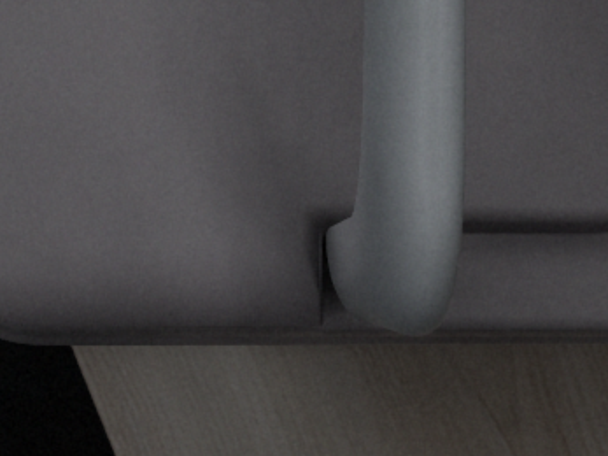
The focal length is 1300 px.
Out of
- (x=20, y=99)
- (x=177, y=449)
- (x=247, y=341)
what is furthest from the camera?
(x=177, y=449)

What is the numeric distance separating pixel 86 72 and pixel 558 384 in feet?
0.720

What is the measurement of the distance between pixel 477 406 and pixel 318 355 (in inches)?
1.97

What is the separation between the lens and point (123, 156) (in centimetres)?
20.9

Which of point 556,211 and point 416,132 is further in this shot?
point 556,211

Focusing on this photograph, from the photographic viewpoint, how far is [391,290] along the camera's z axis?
0.154 m

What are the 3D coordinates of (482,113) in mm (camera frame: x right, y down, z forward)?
(30, -19, 220)

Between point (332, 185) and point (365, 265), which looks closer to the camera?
point (365, 265)

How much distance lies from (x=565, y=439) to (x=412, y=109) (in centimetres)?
25.7

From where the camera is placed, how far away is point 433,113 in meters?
0.146

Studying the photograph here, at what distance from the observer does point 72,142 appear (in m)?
0.207

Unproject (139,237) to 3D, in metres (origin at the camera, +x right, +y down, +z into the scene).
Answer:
(-0.027, 0.002, 0.209)

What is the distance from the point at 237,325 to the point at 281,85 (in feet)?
0.134

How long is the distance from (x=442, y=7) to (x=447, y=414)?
0.258 m

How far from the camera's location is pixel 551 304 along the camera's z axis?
0.229 metres

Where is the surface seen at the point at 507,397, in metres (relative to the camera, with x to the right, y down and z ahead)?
(0.060, 0.050, 0.387)

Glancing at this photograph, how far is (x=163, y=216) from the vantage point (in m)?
0.210

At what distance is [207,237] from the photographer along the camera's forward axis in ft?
0.692

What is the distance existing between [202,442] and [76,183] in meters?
0.208

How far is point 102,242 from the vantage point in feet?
0.681

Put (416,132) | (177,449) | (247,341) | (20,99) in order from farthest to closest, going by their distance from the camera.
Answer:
(177,449) > (247,341) > (20,99) > (416,132)

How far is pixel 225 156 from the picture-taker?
8.34 inches
